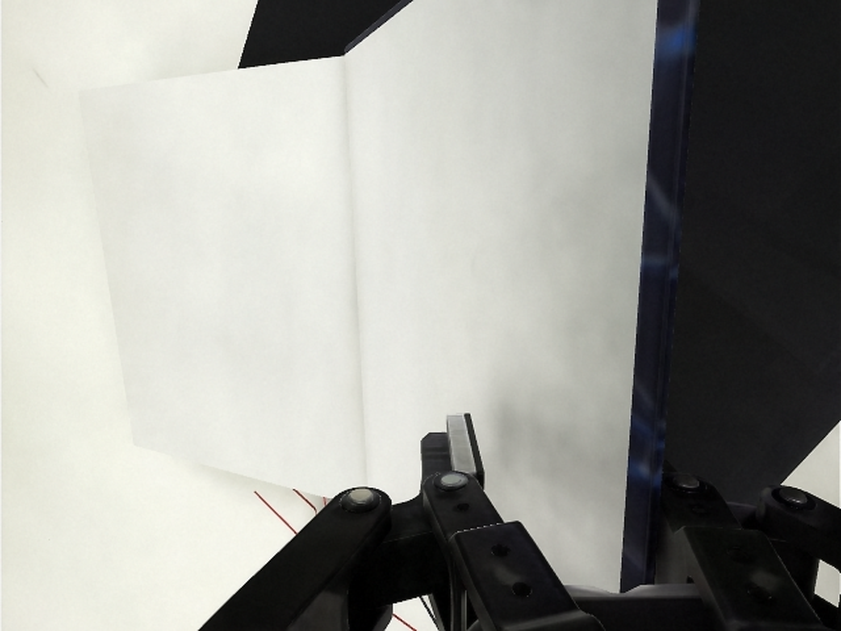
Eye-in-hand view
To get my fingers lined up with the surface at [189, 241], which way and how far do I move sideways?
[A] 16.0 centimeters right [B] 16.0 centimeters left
[B] 16.0 centimeters left
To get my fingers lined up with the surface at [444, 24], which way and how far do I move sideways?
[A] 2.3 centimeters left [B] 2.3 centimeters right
[A] 2.3 centimeters left
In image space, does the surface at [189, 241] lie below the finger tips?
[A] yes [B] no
[B] no
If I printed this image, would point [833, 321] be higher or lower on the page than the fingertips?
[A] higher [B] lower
[A] higher
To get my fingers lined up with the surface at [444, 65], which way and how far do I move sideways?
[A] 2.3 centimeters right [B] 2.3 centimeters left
[B] 2.3 centimeters left
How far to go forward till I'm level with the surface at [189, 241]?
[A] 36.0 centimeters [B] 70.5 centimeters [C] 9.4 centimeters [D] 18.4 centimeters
[D] 18.4 centimeters
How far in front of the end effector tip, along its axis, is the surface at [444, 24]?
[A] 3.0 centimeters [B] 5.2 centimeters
[A] 3.0 centimeters
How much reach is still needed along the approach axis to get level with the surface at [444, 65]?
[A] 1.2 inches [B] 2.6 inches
[A] 1.2 inches
